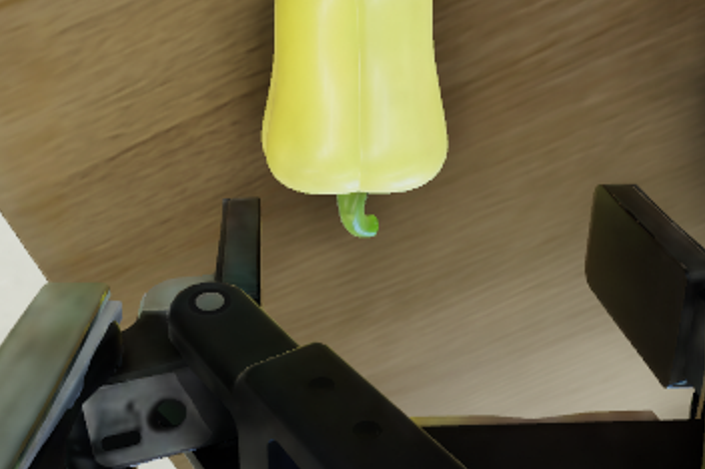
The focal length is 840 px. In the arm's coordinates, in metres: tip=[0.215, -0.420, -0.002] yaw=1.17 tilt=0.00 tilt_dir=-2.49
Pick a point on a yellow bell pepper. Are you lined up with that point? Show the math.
Yellow bell pepper: pixel (351, 47)
Going straight down, the gripper lands at: (399, 176)
Offset right in the image ≈ -0.011 m
Offset up in the image ≈ 0.028 m
Image right, in the arm's axes = (cos(yaw), sin(yaw)) = (cos(1.17), sin(1.17)) = (0.390, 0.921)
Image up, in the arm's axes = (-sin(yaw), cos(yaw)) = (-0.921, 0.390)
Move = offset right * image right + offset up * image up = -0.011 * (0.390, 0.921) + 0.028 * (-0.921, 0.390) = (-0.030, 0.001) m
Goal = tip + move = (0.215, -0.420) + (-0.030, 0.001) = (0.185, -0.419) m
Length of the move = sqrt((-0.030)^2 + 0.001^2) = 0.030 m
Lined up (within 0.02 m)? 0.030 >= 0.02, so no
